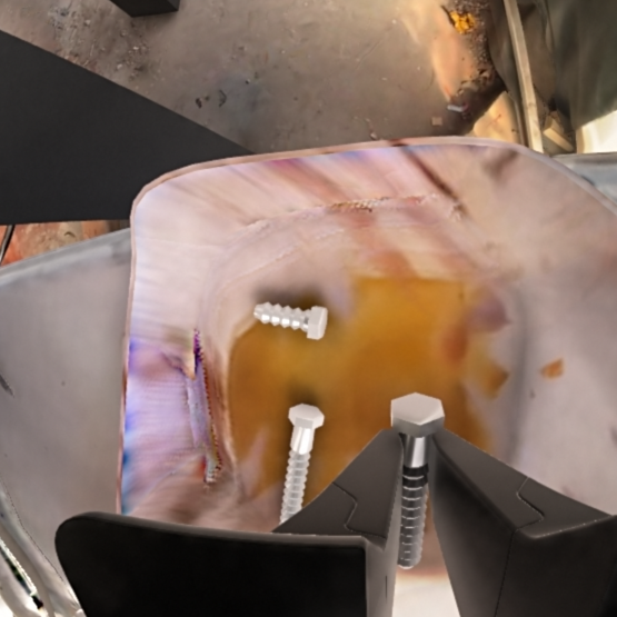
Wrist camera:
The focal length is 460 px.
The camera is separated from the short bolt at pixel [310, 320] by 5.5 inches.
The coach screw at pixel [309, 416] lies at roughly 5.8 inches from the camera.
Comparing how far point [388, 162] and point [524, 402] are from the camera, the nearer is point [388, 162].
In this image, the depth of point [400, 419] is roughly 3.5 inches.
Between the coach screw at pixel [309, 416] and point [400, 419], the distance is 2.5 inches.
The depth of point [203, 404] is 6.4 inches.
